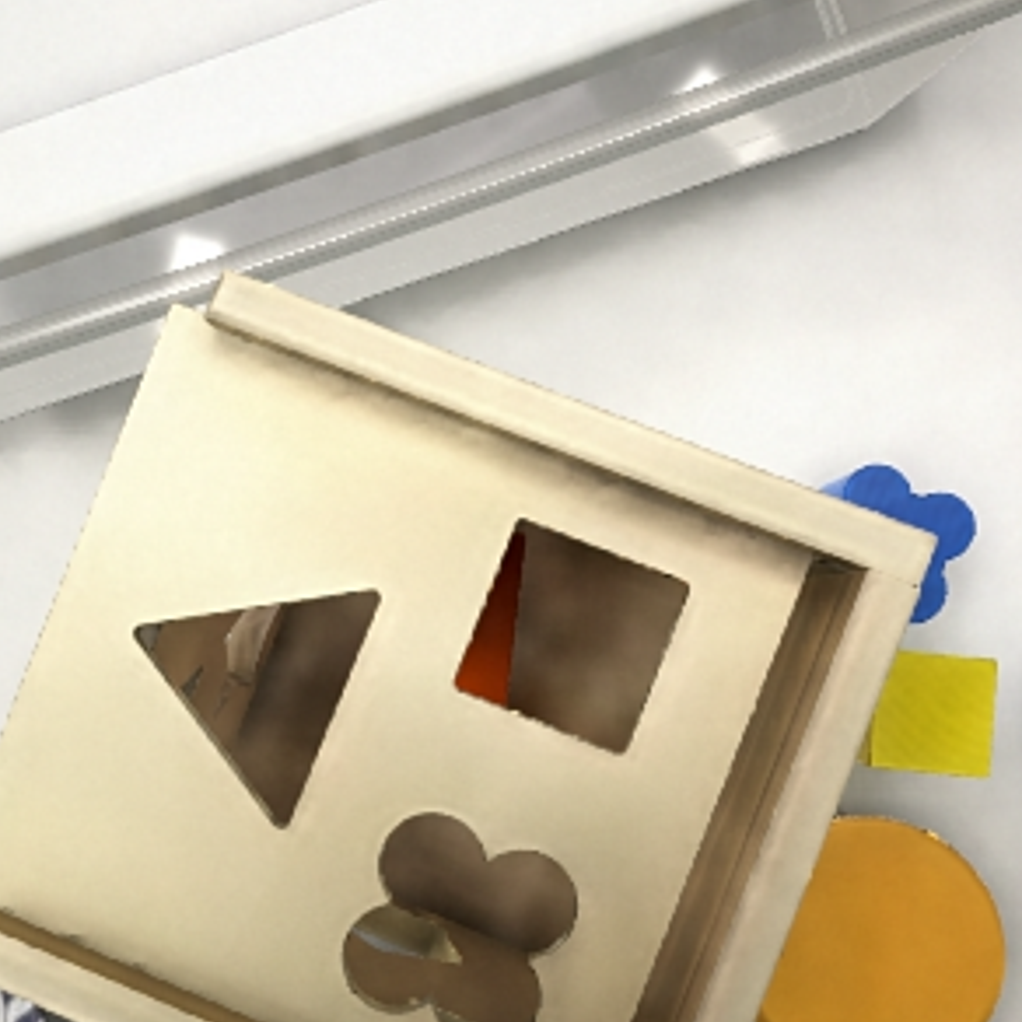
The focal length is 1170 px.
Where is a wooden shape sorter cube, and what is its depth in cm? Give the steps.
Location: (334, 544)
Endpoints: (48, 616), (800, 905)
Size in pixels = sqrt((800 - 48)^2 + (905 - 616)^2) = 806 px
Physical size: about 15.0 cm
Depth = focal length * physical size / size in pixels = 1170 * 15.0 / 806 = 21.8 cm
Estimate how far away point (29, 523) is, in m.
0.36
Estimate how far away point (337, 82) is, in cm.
22.7
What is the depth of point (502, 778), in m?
0.22
